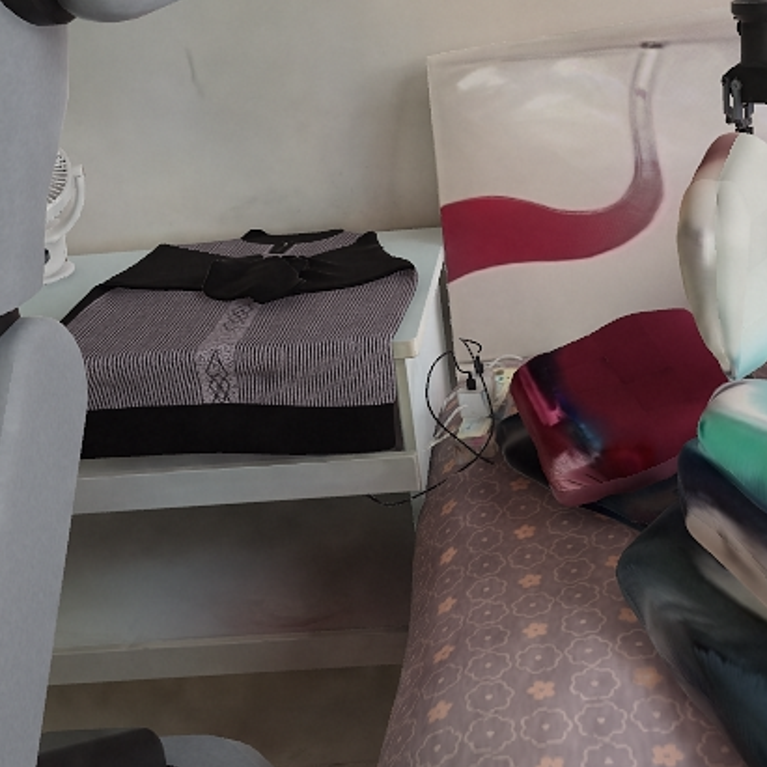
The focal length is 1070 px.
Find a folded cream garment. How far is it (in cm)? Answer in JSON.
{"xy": [743, 290], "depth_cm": 113.9}
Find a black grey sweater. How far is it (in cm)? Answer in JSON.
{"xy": [219, 308], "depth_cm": 147.5}
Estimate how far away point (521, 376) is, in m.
1.437
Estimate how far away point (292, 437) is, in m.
1.362
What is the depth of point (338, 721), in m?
1.681
